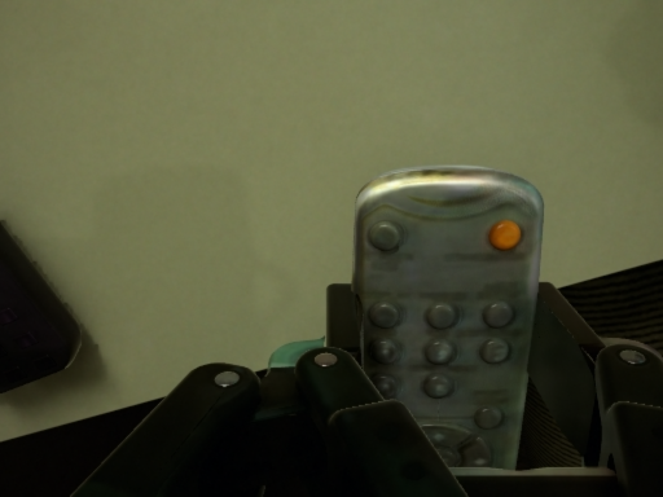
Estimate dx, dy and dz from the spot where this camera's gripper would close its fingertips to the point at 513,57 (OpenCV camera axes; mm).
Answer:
(32, -80, 42)

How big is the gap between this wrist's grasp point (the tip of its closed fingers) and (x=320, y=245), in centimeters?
8.4

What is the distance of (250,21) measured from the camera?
0.678 ft

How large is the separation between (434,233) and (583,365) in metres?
0.04

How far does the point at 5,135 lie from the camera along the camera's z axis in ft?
0.74

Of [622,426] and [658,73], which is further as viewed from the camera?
[658,73]

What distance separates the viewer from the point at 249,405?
11.2 centimetres

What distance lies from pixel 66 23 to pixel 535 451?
16.78 inches

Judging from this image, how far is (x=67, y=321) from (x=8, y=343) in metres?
0.02

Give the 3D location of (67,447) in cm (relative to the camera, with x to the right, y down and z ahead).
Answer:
(-21.9, 16.6, 53.2)

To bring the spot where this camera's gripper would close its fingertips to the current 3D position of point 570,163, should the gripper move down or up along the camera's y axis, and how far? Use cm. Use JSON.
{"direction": "up", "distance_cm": 4.8}

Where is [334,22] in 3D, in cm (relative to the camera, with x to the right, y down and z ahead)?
(0.1, -7.3, 20.7)

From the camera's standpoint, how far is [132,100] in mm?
219

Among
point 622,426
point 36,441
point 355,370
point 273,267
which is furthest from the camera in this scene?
point 36,441

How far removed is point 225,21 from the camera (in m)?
0.21

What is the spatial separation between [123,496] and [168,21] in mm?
162

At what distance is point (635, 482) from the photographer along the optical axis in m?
0.09

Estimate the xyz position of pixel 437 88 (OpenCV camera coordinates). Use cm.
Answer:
(3.6, -5.4, 21.7)

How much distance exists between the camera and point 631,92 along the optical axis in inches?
8.58

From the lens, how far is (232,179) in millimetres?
233

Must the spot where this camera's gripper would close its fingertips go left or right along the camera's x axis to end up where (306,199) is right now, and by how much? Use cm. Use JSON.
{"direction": "left", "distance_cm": 3.7}

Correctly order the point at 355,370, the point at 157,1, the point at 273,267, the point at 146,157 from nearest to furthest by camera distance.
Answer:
the point at 355,370, the point at 157,1, the point at 146,157, the point at 273,267

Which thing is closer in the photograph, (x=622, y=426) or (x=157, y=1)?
(x=622, y=426)

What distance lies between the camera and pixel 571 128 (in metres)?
0.22

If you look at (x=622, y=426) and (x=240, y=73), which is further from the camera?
(x=240, y=73)

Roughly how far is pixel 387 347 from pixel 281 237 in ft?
0.31

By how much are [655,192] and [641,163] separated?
0.045ft
